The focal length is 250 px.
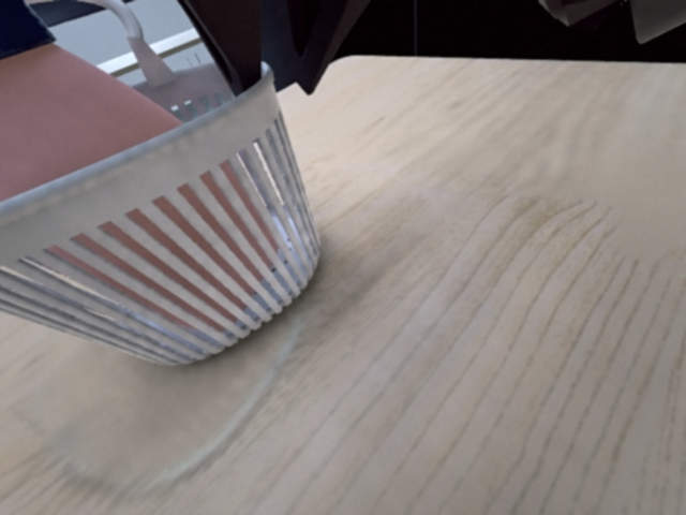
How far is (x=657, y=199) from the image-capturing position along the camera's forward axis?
12.6cm

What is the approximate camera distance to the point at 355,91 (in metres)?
0.316

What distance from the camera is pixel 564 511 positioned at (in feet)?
0.235

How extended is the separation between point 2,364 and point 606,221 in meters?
0.359

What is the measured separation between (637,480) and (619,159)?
0.555 ft

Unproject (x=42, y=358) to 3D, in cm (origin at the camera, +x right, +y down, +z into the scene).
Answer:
(-18.0, 6.1, 16.0)

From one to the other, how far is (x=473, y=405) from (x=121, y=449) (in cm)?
15.0

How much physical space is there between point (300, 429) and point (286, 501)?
21mm

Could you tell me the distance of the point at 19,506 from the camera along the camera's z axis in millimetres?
111

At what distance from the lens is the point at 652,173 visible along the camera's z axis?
0.448ft

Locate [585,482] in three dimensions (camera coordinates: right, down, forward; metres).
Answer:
(0.074, 0.068, 0.074)

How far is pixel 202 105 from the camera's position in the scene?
5.51 inches

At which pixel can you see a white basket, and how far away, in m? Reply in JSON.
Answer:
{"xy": [133, 170], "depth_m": 0.065}

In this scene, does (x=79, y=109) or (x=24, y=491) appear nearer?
(x=79, y=109)

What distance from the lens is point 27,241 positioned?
0.217 ft

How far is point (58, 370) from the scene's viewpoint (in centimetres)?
15.1

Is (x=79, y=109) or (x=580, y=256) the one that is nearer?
(x=79, y=109)

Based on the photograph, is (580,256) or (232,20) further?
(580,256)
